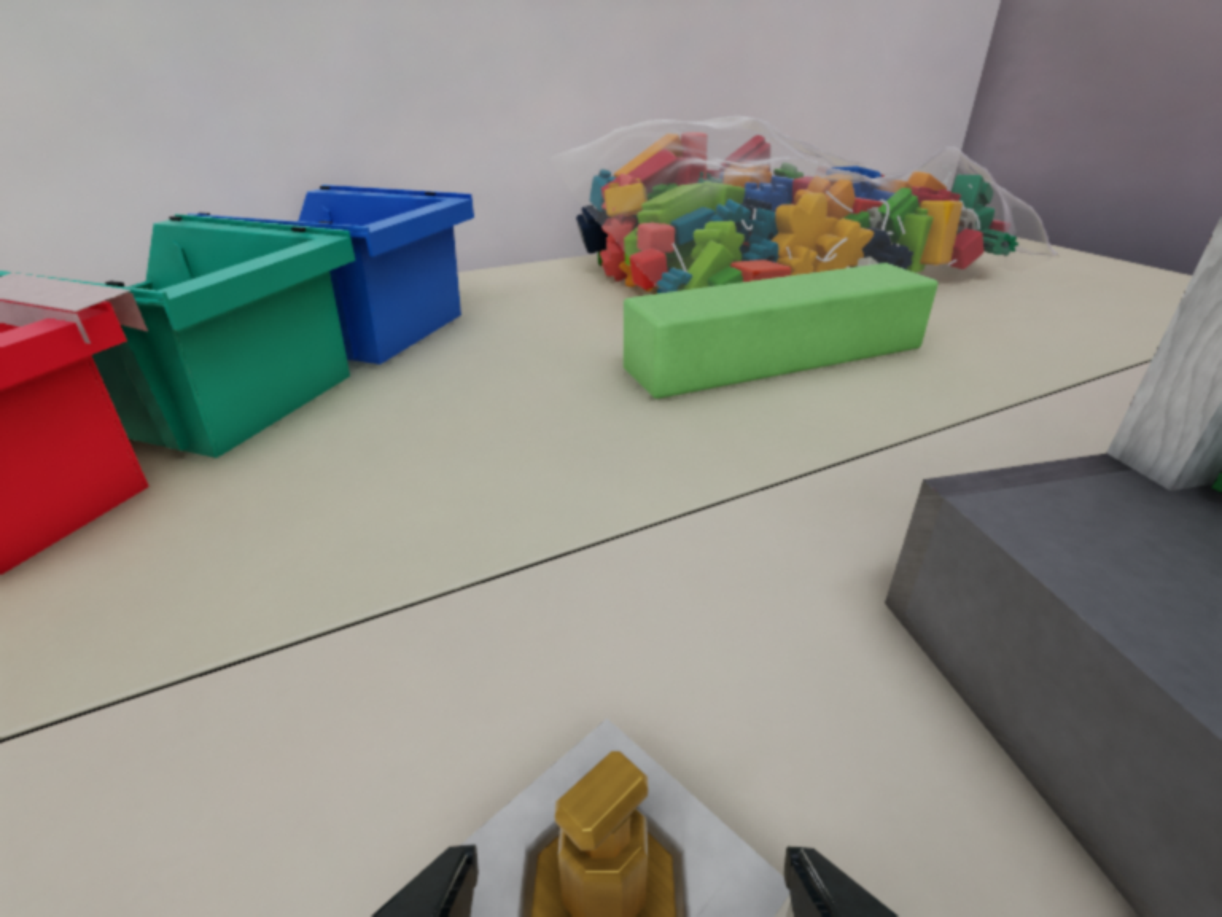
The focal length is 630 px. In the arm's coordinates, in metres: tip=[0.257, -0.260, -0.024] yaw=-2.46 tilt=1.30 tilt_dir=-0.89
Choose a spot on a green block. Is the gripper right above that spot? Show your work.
Green block: at (831, 330)
Spot straight below the gripper: below the picture
Gap right in the picture ~ 0.123 m
Gap up in the picture ~ 0.298 m
Picture right, in the arm's axes = (cos(yaw), sin(yaw)) = (cos(-2.46), sin(-2.46)) = (-0.777, -0.630)
Picture up, in the arm's axes = (-sin(yaw), cos(yaw)) = (0.630, -0.777)
Move = gap right * picture right + gap up * picture up = 0.123 * (-0.777, -0.630) + 0.298 * (0.630, -0.777) = (0.092, -0.309) m
New position = tip + move = (0.257, -0.260) + (0.092, -0.309) = (0.349, -0.569) m
Length of the move = sqrt(0.092**2 + (-0.309)**2) = 0.322 m
Lined up (within 0.02 m)? 0.322 >= 0.02, so no
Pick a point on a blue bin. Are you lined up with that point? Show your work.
Blue bin: at (398, 261)
Spot straight below the gripper: below the picture
Gap right in the picture ~ -0.126 m
Gap up in the picture ~ 0.332 m
Picture right, in the arm's axes = (cos(yaw), sin(yaw)) = (cos(-2.46), sin(-2.46)) = (-0.777, -0.630)
Picture up, in the arm's axes = (-sin(yaw), cos(yaw)) = (0.630, -0.777)
Move = gap right * picture right + gap up * picture up = -0.126 * (-0.777, -0.630) + 0.332 * (0.630, -0.777) = (0.307, -0.179) m
New position = tip + move = (0.257, -0.260) + (0.307, -0.179) = (0.564, -0.439) m
Length of the move = sqrt(0.307**2 + (-0.179)**2) = 0.355 m
Lined up (within 0.02 m)? 0.355 >= 0.02, so no
